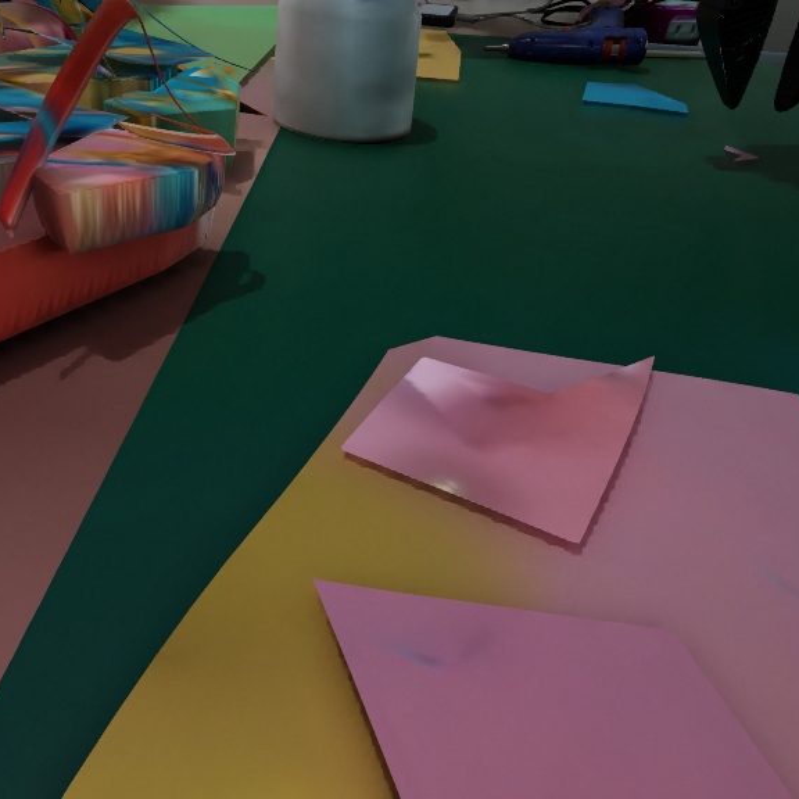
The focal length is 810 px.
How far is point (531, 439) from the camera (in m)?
0.211
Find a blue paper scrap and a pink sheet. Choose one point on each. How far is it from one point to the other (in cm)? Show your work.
Blue paper scrap: at (590, 93), depth ≈ 57.5 cm
Pink sheet: at (419, 422), depth ≈ 21.6 cm
Difference in the image plane ≈ 28.1 cm
Depth difference = 57.5 − 21.6 = 35.9 cm
Distance = √(difference in the image plane² + depth difference²) = √(28.1² + 35.9²) = 45.6 cm
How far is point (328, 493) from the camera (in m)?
0.195
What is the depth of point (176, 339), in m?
0.262
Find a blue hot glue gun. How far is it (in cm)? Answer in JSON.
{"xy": [595, 46], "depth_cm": 65.4}
